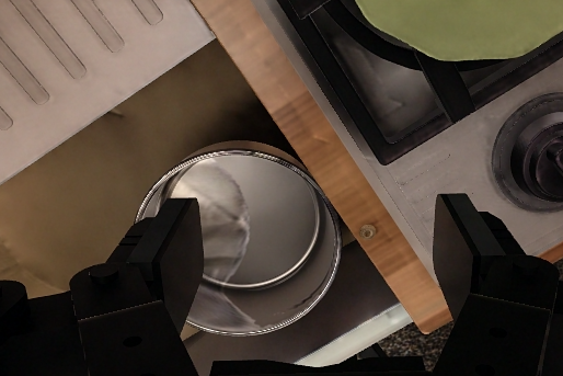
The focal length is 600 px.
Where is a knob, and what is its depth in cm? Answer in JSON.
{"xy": [546, 146], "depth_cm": 22.3}
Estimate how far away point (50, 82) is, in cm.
22.8
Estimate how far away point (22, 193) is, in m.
0.345
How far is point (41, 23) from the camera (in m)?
0.219
